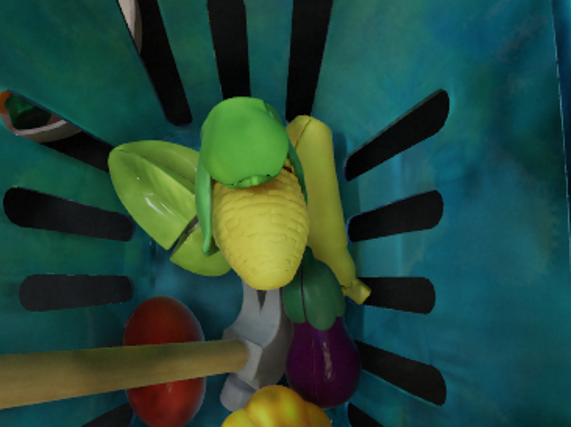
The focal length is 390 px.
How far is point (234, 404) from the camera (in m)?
0.19
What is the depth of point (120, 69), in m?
0.17
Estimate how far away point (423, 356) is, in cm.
14.5
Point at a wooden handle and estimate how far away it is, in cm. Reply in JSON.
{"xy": [247, 365], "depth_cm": 18.0}
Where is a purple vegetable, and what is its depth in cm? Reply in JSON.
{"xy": [336, 359], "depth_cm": 17.0}
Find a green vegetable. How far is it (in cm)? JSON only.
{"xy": [163, 206], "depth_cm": 17.8}
